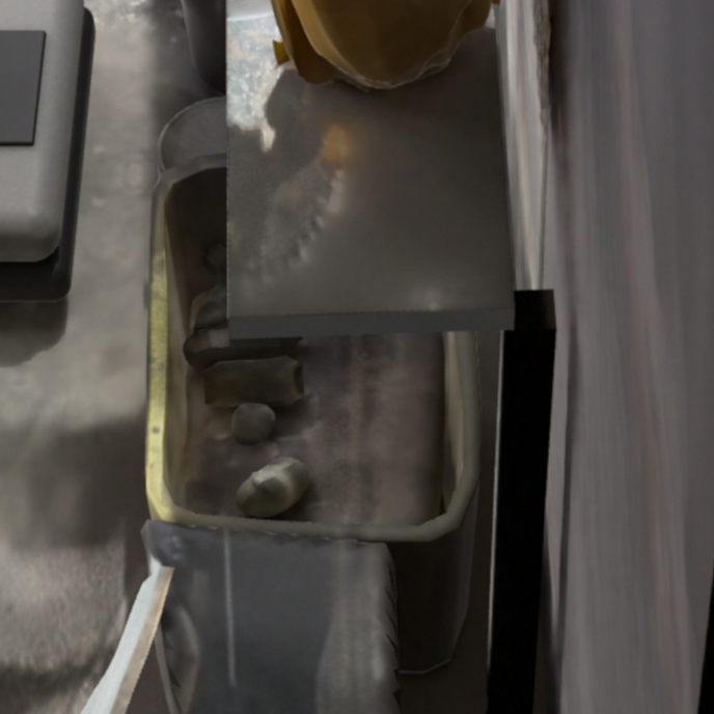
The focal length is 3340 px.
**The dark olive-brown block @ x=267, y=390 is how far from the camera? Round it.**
roughly 4.0 metres

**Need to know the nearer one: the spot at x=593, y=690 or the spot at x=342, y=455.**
the spot at x=593, y=690

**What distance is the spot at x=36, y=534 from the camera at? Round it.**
roughly 4.2 metres

